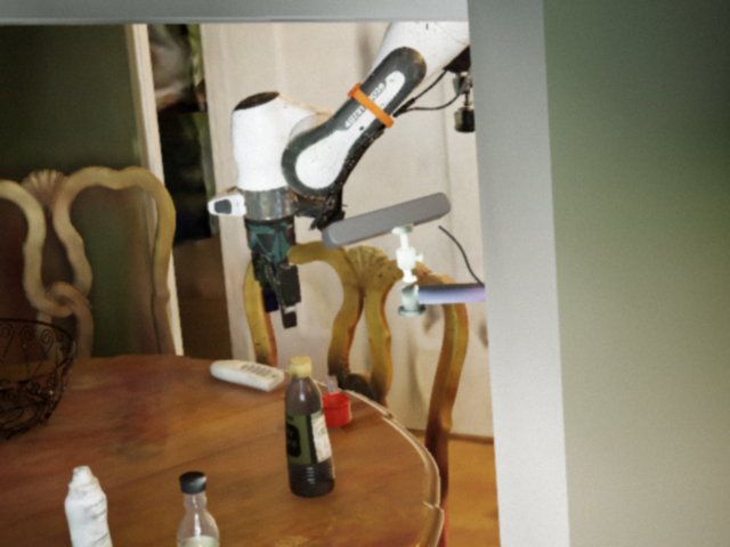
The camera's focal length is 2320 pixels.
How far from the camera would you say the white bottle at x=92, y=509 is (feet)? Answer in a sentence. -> The depth is 10.2ft.
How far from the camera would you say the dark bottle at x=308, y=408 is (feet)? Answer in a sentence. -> The depth is 11.1ft.
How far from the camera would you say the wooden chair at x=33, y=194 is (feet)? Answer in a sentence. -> The depth is 14.5ft.
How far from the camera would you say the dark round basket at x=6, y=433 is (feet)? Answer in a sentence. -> The depth is 12.1ft.
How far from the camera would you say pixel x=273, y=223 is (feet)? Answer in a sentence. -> The depth is 11.2ft.
